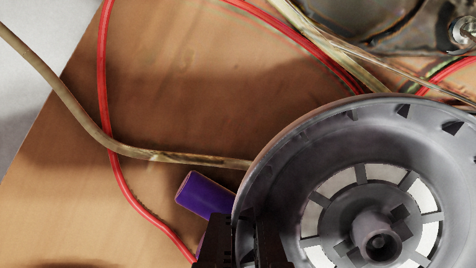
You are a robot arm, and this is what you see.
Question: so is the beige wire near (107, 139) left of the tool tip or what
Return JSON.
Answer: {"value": true}

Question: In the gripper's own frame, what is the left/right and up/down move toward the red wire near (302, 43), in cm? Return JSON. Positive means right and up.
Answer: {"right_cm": 2.5, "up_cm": 6.3}

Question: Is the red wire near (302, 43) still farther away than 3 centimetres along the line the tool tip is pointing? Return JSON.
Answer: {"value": true}

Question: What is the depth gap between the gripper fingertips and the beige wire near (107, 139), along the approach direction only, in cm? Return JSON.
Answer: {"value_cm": 4.1}

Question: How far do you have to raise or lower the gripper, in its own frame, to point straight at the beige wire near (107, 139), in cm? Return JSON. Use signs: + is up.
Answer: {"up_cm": 2.3}

